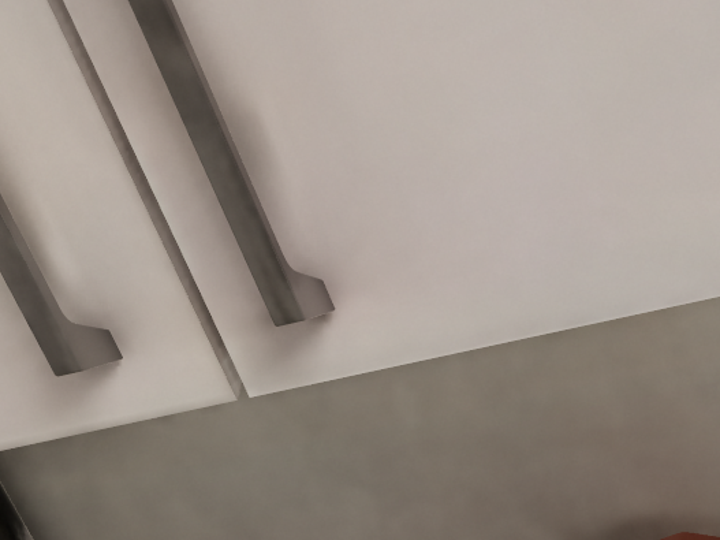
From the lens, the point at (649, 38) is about 50.3 cm away.
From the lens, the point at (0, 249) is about 54.5 cm away.
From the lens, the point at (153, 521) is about 106.2 cm away.
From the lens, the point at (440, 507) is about 101.9 cm away.
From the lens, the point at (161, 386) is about 60.1 cm away.
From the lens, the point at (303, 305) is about 54.3 cm away.
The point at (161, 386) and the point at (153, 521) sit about 48.0 cm from each other.
